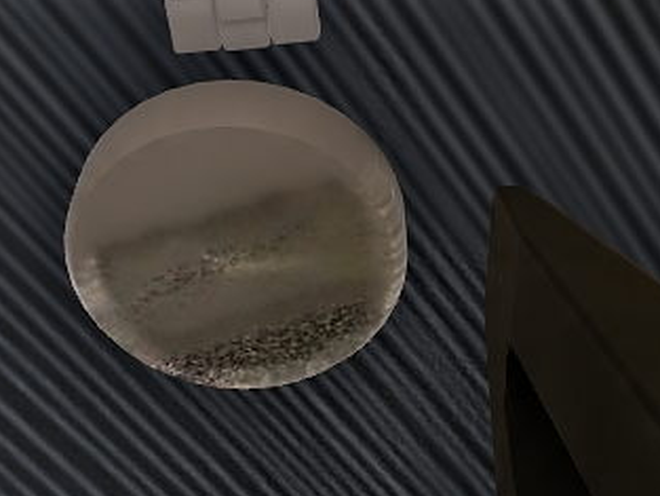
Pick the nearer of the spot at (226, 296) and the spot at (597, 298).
Going with the spot at (597, 298).
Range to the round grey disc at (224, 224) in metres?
I'd estimate 0.118 m.
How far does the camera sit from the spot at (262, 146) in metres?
I'd say 0.113 m.
